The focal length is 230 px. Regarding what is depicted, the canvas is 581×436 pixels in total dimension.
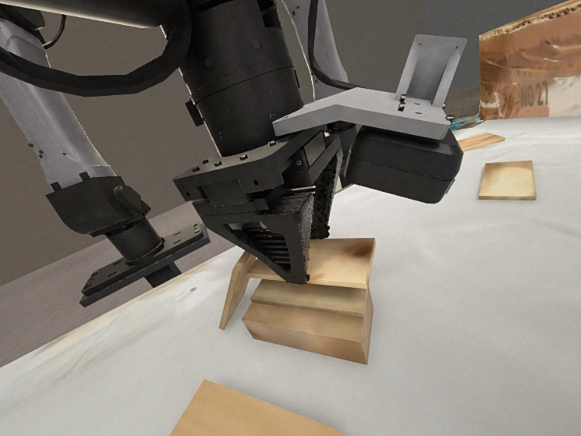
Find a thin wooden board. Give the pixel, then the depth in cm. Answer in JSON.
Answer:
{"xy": [349, 259], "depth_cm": 16.3}

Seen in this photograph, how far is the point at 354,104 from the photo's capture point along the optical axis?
0.289 ft

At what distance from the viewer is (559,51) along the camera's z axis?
34.2cm

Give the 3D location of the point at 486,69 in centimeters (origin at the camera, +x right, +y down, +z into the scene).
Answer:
(37.9, -28.7, 44.2)

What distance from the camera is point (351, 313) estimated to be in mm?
161

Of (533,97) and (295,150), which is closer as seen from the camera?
(295,150)

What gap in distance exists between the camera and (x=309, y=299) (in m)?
0.18

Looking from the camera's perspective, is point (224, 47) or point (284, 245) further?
point (284, 245)

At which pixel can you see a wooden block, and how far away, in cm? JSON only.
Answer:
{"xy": [269, 320], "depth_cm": 18.2}

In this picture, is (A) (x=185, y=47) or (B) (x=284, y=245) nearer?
(A) (x=185, y=47)

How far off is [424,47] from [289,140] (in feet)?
0.23

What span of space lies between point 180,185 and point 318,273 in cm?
10.5

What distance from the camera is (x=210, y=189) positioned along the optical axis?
0.367ft

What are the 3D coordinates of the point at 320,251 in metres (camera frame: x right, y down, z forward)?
(0.024, 0.027, 0.182)

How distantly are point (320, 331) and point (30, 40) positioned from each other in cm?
48.2

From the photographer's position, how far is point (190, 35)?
92 mm

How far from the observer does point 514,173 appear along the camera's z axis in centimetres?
28.6

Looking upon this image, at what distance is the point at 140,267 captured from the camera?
0.37 metres

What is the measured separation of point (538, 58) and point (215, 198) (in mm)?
559
